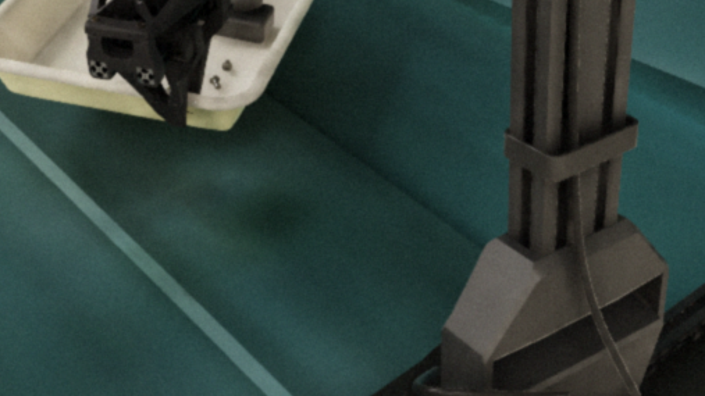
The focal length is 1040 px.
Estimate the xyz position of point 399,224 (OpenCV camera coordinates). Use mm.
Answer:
(33, 19, 742)

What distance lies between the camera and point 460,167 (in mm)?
800

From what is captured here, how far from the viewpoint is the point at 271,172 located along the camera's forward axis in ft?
2.564

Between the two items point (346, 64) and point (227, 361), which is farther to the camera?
point (346, 64)

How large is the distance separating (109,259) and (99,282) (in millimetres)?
23

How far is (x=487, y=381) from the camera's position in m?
0.404

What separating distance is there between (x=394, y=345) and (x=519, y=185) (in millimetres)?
280

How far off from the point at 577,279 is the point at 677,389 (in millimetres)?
276

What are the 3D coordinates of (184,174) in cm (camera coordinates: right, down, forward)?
(-12.5, -1.8, 77.6)

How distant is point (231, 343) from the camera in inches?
25.54

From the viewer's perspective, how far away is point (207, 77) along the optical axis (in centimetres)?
80.9

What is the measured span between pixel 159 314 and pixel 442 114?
307 mm

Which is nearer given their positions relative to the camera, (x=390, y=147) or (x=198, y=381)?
(x=198, y=381)

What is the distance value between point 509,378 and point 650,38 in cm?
49.5

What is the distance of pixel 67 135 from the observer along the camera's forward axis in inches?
31.78

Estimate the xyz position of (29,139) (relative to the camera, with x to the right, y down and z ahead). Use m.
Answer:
(-0.249, -0.045, 0.801)

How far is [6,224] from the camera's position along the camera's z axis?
72.6cm

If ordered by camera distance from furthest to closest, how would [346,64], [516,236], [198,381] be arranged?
[346,64]
[198,381]
[516,236]

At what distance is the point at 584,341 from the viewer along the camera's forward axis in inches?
17.22

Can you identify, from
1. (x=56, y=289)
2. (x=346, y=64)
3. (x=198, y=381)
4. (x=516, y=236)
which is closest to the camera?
(x=516, y=236)

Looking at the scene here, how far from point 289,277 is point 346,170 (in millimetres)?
123

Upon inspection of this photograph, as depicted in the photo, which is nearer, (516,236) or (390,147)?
(516,236)

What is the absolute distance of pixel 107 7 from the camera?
2.036 ft
